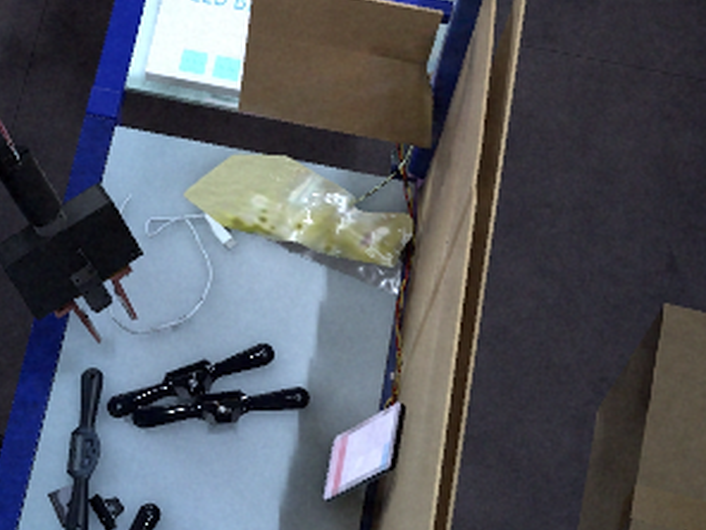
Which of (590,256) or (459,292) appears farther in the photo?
(590,256)

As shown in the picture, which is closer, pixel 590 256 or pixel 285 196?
pixel 285 196

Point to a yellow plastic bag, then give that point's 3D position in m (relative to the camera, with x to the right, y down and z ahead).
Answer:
[339,235], at (-0.016, -0.036, 2.418)

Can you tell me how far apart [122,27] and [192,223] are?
298 mm

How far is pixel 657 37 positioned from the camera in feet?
11.454

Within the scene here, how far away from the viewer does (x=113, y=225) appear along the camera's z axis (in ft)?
7.141

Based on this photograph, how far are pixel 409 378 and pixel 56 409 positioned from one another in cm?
41.4

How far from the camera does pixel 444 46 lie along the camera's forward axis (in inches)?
86.87

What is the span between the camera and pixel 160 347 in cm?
234.8

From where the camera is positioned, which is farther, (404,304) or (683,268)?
(683,268)

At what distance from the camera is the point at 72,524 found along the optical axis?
2229 mm

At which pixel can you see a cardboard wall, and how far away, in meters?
(444, 232), 2.110 meters

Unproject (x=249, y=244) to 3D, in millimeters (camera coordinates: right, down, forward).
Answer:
(-126, -25, 2417)

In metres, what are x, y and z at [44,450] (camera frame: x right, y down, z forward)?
(-0.356, 0.213, 2.279)

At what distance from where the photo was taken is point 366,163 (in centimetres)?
332.2

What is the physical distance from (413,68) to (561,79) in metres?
1.234

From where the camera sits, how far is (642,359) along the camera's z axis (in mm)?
2873

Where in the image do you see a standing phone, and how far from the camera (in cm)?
(347, 464), 225.6 cm

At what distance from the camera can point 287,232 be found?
7.913 ft

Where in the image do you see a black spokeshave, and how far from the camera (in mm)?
[94,387], 2303 mm

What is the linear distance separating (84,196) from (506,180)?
4.218 ft
